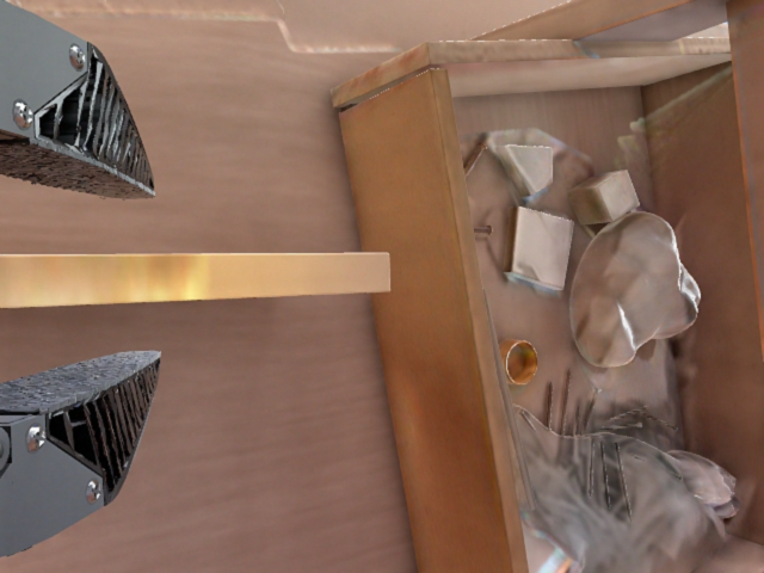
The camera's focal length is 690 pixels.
| required vertical gripper shift to the small block at (x=586, y=199), wrist frame | Up: 1.8 inches |
| fingertip plane to the flat square block at (x=544, y=263) | 10.3 inches |
| forward distance from the jaw tips along the gripper's axis to the wedge-shaped block at (x=536, y=165) | 10.2 inches |
| lateral move to align with pixel (x=575, y=353) | Right: 6.6 inches |
| gripper approach offset of pixel (x=575, y=353) | 11.5 inches |
| L/R of the flat square block at (x=544, y=263) w.r.t. gripper | Right |
